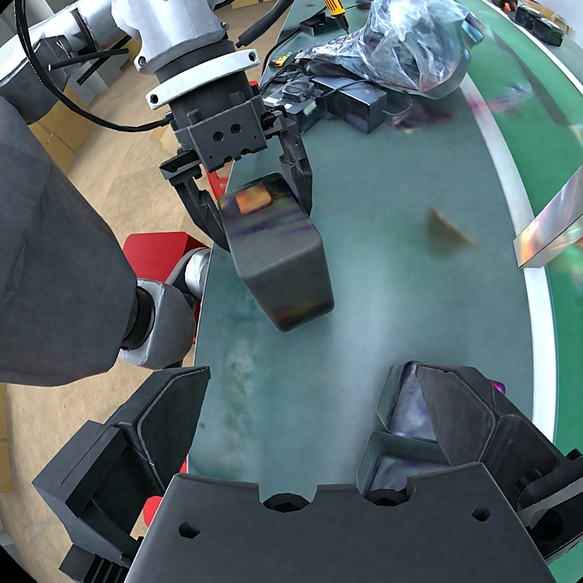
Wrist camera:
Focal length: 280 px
Range to the grey post seen at (x=581, y=202)?
=> It's about 0.136 metres away.
Quick one: depth of pixel (x=477, y=305)?
=> It's roughly 0.263 metres from the lens.
Work out how far pixel (x=204, y=311) is from the camera's viewpoint.
=> Somewhere near 0.331 metres.
Estimate the camera's range to the black open box seen at (x=321, y=22).
=> Maybe 0.521 metres.
